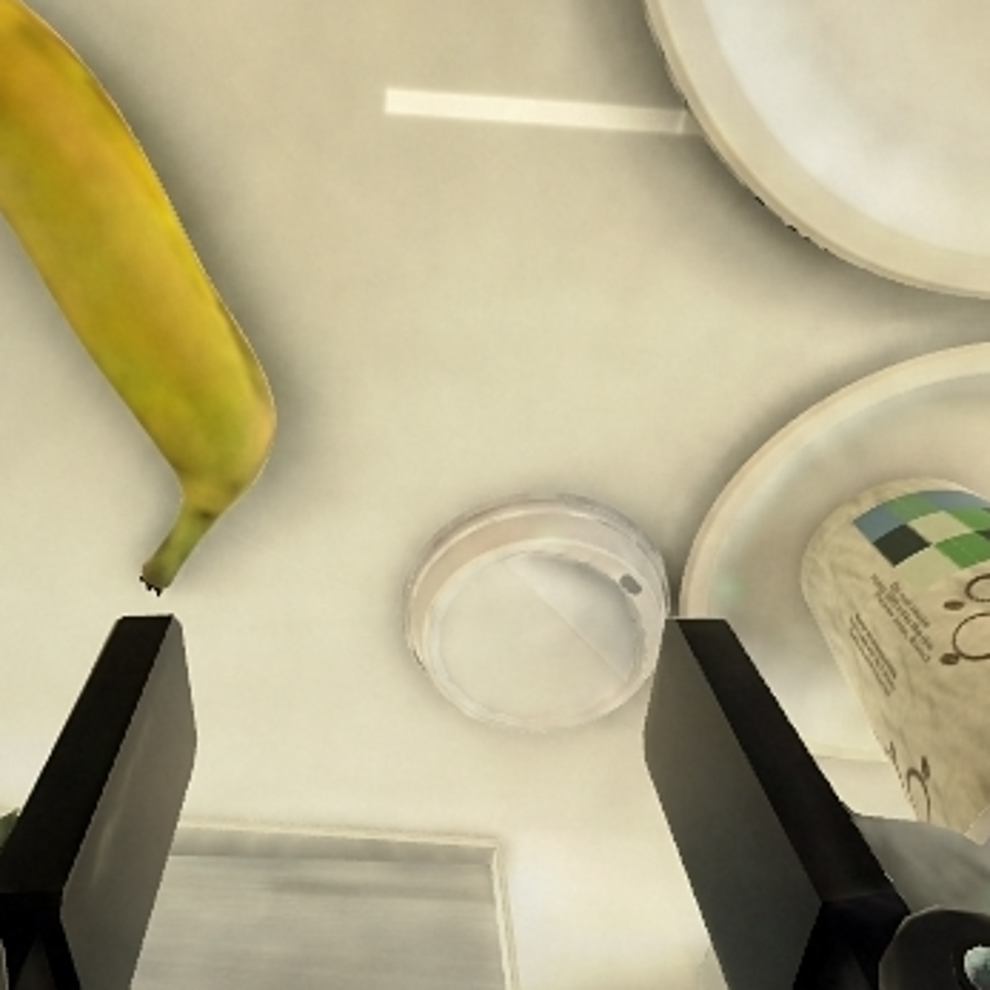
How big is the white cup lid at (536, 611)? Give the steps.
Physical span ≈ 8.3 cm
Opposite edges: (422, 669), (658, 551)
Span in the image = sqrt((658 - 422)^2 + (669 - 551)^2) = 264 px
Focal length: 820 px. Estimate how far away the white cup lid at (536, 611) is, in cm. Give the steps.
Distance from the camera = focal length * physical span / span in the image = 820 * 8.3 / 264 = 25.8 cm
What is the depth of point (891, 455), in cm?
24.4
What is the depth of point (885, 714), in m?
0.202
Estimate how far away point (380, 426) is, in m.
0.246
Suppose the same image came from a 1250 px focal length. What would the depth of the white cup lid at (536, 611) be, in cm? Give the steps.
Distance from the camera = focal length * physical span / span in the image = 1250 * 8.3 / 264 = 39.3 cm
